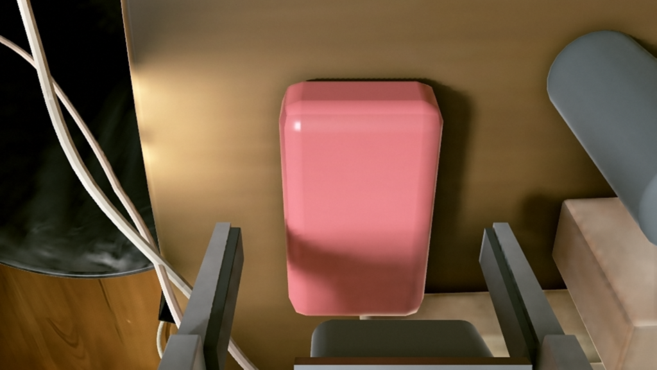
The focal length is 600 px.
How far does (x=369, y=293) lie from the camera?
19.1 centimetres

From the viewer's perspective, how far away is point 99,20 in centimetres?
62.7

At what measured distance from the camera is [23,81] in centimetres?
53.2

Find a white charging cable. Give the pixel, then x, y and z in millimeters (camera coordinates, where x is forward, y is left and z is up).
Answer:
(151, 252), at (207, 61, -23)

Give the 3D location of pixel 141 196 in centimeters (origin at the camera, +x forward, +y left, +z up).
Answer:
(49.3, 15.4, -0.9)

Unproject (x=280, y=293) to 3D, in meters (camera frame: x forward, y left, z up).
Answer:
(0.225, 0.018, -0.041)

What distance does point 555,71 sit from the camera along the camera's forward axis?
0.17 m

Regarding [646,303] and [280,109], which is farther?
[280,109]

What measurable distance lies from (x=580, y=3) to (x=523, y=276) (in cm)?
7.7

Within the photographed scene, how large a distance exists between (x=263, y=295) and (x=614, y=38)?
14.5 centimetres

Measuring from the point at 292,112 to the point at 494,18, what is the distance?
0.206ft

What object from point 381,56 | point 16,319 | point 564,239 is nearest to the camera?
point 381,56

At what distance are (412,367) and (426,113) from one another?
0.328ft

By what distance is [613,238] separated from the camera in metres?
0.18

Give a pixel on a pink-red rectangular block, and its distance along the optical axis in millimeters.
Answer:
(367,254), 182 millimeters

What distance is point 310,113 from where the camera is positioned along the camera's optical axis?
0.520ft

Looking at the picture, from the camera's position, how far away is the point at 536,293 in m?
0.15

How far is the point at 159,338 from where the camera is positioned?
887 mm

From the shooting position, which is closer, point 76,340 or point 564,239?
point 564,239
